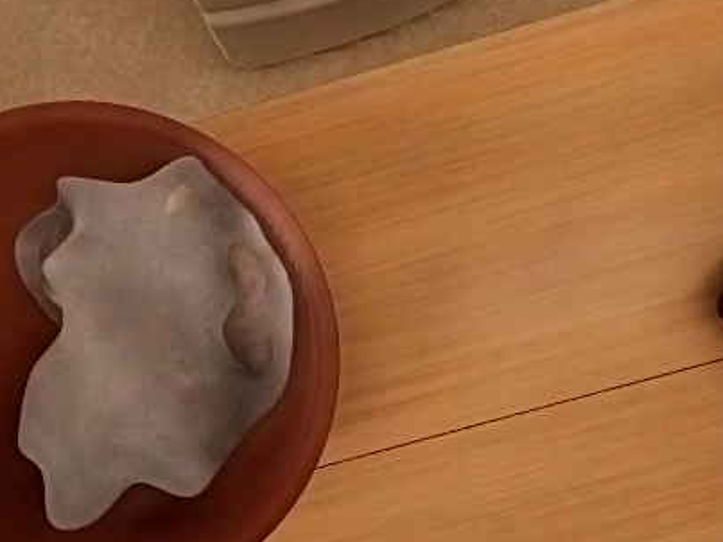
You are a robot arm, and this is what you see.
Estimate the camera's range to the crumpled grey cloth at 171,411. Use a full sentence. The camera is separated from the crumpled grey cloth at 171,411 by 5.6 in.
Given pixel 478,189 and pixel 115,384, return the one closer to the camera. Use a full sentence. Between pixel 478,189 and pixel 115,384, the lens is nearest to pixel 115,384.
I want to know how far pixel 526,501 is from the camera. Use a full sentence. The camera is separated from pixel 526,501 by 8.1 in.
how far is pixel 115,384 from the crumpled grey cloth at 171,411 in real life
Use a full sentence. The 3D distance between the crumpled grey cloth at 171,411 and pixel 115,384 comes to 0.7 in.
At what distance from the camera does pixel 566,241 appear? Use a full sentence. The z-distance from the camera to pixel 566,241 is 7.8 in.
